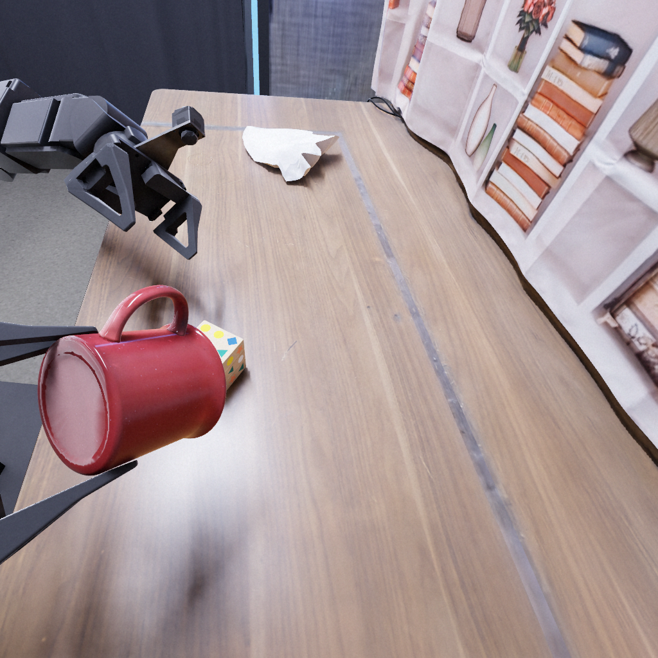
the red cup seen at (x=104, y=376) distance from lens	202 millimetres.
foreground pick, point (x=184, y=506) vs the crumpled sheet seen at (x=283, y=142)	Point (x=184, y=506).
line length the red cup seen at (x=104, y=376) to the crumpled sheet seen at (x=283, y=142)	749 millimetres.
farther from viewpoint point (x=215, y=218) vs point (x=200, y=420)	Point (x=215, y=218).
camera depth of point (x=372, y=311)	573 millimetres.
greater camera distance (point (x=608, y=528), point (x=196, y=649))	Point (x=608, y=528).
